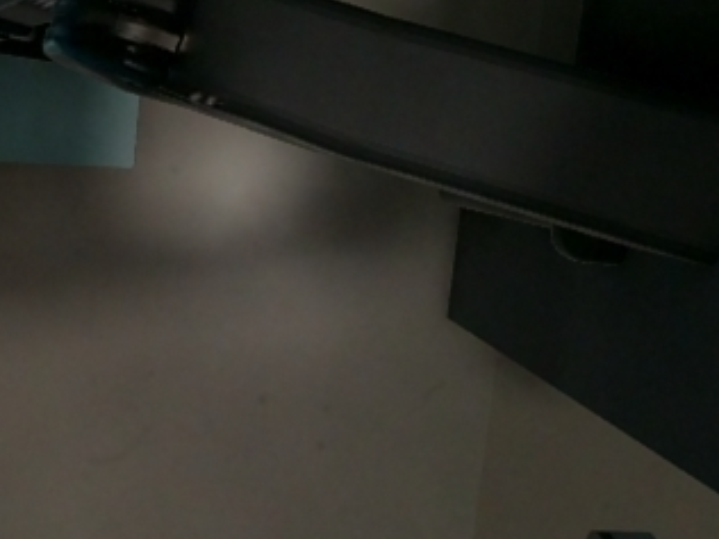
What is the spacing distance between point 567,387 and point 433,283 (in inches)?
14.83

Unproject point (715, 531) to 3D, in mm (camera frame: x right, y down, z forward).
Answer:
(388, 286, 1314)

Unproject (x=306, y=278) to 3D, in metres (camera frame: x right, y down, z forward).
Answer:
(-0.055, 0.009, 1.210)

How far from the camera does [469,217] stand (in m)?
1.19

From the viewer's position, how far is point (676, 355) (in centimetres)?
70.1

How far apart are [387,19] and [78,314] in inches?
25.07

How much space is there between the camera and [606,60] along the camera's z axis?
773mm

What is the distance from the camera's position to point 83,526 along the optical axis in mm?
1201

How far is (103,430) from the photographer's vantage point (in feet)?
3.92

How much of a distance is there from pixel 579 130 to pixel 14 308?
70.2 cm

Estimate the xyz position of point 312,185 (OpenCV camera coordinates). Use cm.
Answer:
(-4.8, -8.4, 120.1)

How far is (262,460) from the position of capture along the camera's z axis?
4.016 feet

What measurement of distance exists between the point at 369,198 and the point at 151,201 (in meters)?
0.22

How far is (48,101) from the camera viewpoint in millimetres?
1111

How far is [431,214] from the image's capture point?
4.015 feet

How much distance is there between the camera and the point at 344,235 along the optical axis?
1212mm
